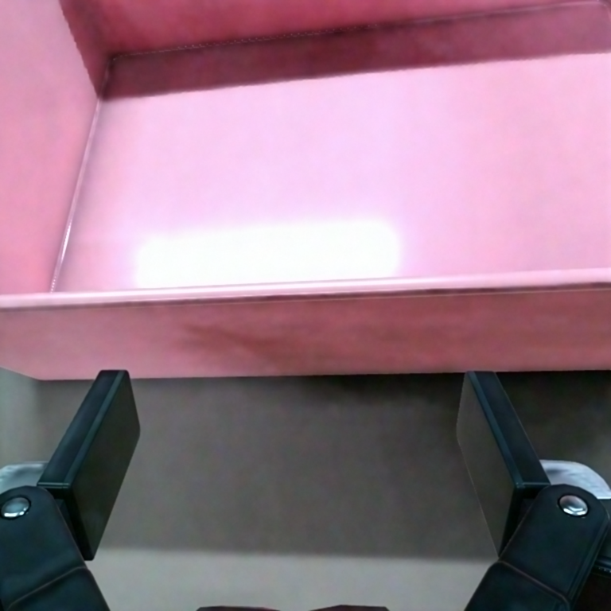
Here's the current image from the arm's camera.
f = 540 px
Operator: Along the viewing direction, how far away is the spot at pixel x=189, y=83 in millimetres?
Robot: 325 mm
Operator: So how far is the spot at pixel x=189, y=83 from the spot at pixel x=487, y=355 in millimetres?
Robot: 240 mm
Operator: Judging from the image, how far is the spot at pixel x=116, y=162 from the spot at pixel x=52, y=447 in millimetres?
Robot: 159 mm
